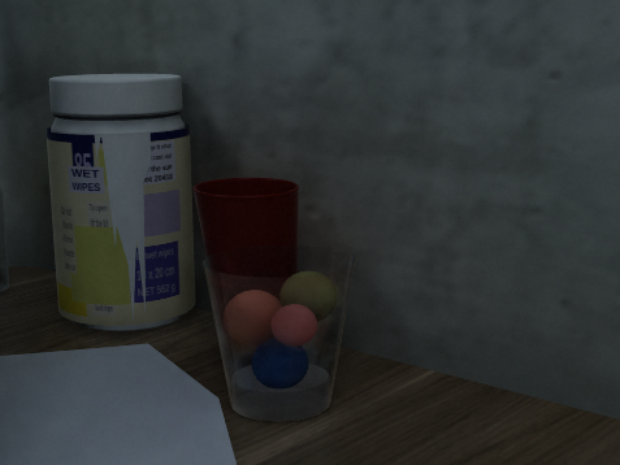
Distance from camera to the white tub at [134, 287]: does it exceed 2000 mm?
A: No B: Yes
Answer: A
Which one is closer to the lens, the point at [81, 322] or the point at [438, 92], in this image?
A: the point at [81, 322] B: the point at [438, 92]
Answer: B
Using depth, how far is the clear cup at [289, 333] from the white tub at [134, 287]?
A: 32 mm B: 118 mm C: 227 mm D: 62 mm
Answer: C
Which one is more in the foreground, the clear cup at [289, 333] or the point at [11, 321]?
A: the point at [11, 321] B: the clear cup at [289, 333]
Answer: B
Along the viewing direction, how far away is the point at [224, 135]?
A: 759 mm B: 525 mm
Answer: A
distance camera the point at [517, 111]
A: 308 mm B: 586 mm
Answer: B
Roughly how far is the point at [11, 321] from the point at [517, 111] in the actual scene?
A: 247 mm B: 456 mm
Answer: B
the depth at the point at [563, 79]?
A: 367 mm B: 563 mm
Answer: B
